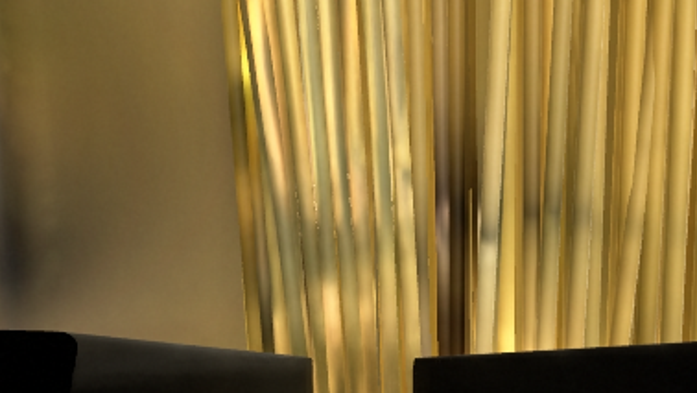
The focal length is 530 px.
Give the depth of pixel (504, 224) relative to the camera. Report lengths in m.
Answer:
The camera sees pixel (504, 224) at a depth of 0.12 m.
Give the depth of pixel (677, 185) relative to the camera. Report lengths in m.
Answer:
The camera sees pixel (677, 185) at a depth of 0.11 m.
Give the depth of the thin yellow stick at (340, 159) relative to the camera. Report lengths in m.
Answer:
The camera sees the thin yellow stick at (340, 159) at a depth of 0.11 m.
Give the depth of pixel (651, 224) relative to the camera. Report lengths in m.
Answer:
The camera sees pixel (651, 224) at a depth of 0.11 m.
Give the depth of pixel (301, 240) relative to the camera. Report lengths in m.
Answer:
The camera sees pixel (301, 240) at a depth of 0.12 m.
